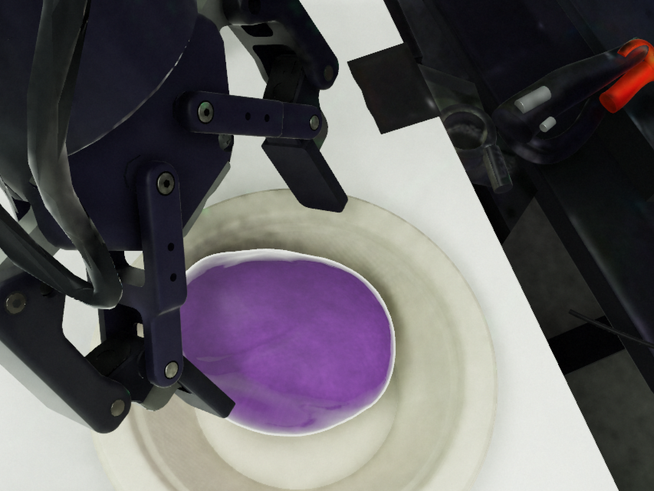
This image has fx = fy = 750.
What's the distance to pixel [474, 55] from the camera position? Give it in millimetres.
459 mm or so.
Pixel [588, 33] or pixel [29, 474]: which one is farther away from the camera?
My answer is pixel [588, 33].
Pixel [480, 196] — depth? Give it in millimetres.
It's roughly 449 mm from the lens.
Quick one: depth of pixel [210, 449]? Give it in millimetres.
309 mm, roughly.
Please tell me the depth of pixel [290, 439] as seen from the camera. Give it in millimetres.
Roughly 314 mm from the viewpoint.
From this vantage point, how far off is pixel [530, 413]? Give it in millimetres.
Its depth is about 327 mm.
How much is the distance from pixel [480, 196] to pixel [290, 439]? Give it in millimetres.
roughly 204 mm
